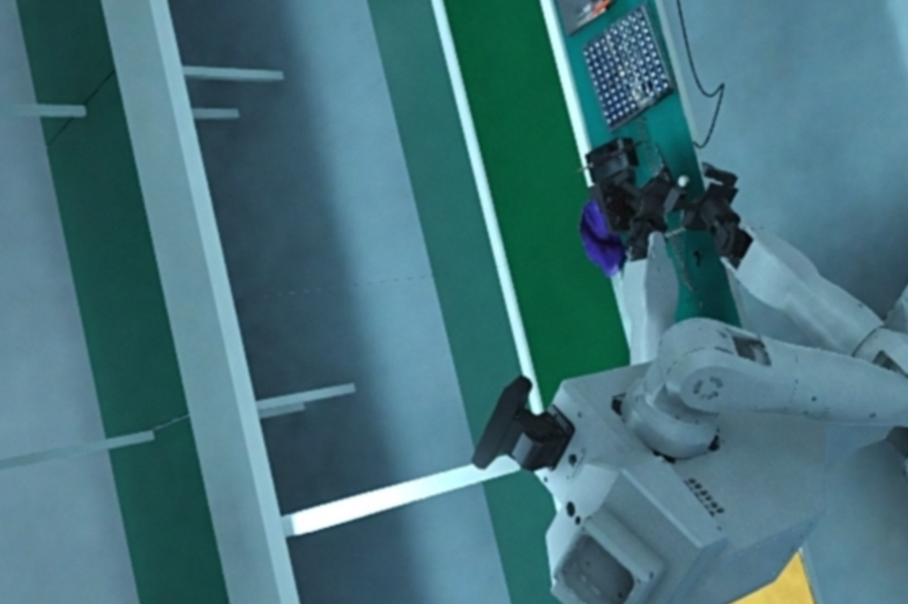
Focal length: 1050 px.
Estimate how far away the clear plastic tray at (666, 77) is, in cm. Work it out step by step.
True size ≈ 22.4 cm
Edges: (613, 22), (643, 111)
Apparent size = sqrt((643 - 613)^2 + (111 - 22)^2) = 94 px
Depth = focal length * true size / apparent size = 1050 * 22.4 / 94 = 250.2 cm
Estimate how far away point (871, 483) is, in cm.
293.9
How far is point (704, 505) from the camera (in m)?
1.561
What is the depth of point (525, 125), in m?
2.696
